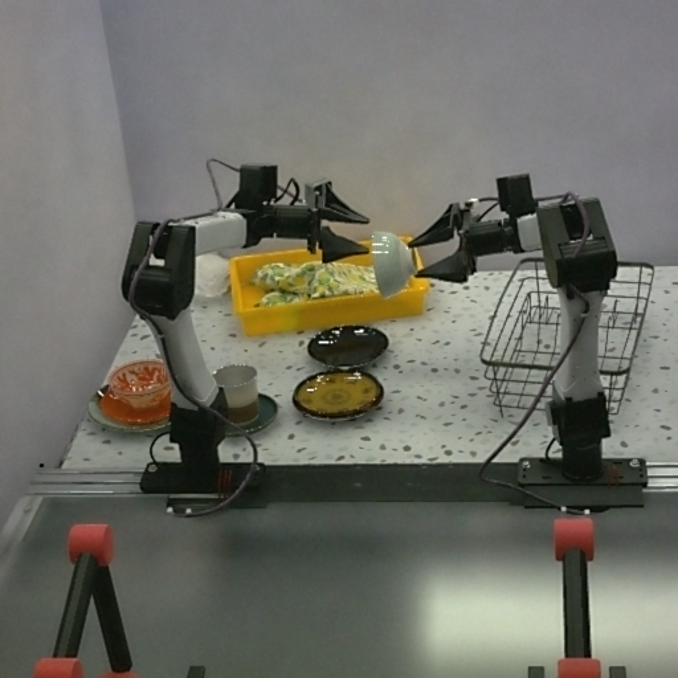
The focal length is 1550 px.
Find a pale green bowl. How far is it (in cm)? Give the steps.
Position in the image: (387, 266)
Edge pixels: (394, 235), (394, 295)
Apparent span = 295 - 235 = 60 px
True span ≈ 9.8 cm
Distance from the camera = focal length · true span / apparent span = 1550 · 9.8 / 60 = 253.2 cm
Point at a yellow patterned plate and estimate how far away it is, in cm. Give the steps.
Position in the image: (330, 399)
Edge pixels: (293, 391), (380, 391)
Apparent span = 380 - 293 = 87 px
True span ≈ 15.1 cm
Distance from the camera = focal length · true span / apparent span = 1550 · 15.1 / 87 = 269.0 cm
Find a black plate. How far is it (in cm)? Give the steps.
Position in the image: (352, 348)
Edge pixels: (307, 350), (389, 342)
Apparent span = √((389 - 307)² + (350 - 342)²) = 82 px
True span ≈ 15.1 cm
Distance from the camera = focal length · true span / apparent span = 1550 · 15.1 / 82 = 285.4 cm
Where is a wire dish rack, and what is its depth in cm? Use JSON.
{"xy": [502, 363], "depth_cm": 254.2}
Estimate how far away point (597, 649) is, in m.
2.067
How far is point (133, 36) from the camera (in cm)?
299.2
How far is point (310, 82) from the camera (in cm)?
299.6
